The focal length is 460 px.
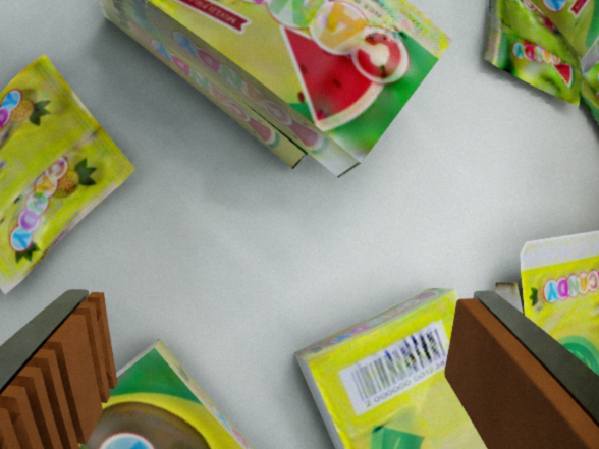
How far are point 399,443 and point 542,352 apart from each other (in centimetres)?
10.3

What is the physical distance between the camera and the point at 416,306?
0.476 feet

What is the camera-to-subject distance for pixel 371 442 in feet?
0.439

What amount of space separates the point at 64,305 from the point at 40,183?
9.2 cm

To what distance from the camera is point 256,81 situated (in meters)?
0.118

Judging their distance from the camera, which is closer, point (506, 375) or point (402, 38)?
point (506, 375)

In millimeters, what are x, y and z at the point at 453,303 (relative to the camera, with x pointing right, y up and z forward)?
(51, -26, 145)

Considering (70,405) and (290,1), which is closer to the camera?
(70,405)

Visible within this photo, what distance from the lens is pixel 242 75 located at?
120mm

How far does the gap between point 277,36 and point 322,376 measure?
0.326 feet

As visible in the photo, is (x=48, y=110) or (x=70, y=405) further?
(x=48, y=110)

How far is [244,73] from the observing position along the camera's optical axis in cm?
11.8

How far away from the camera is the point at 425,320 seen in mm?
142

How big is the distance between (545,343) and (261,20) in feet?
0.351

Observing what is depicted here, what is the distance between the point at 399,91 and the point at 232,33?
4.9 cm

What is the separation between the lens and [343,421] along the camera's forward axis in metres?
0.132

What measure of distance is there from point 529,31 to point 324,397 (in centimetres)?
17.9

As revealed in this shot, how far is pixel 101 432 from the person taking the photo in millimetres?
116

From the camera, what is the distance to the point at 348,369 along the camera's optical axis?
135 mm

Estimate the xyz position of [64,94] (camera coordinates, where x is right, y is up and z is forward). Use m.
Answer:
(-0.081, 0.046, 0.141)

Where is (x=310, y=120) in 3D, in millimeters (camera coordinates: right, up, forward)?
(3, 27, 119)
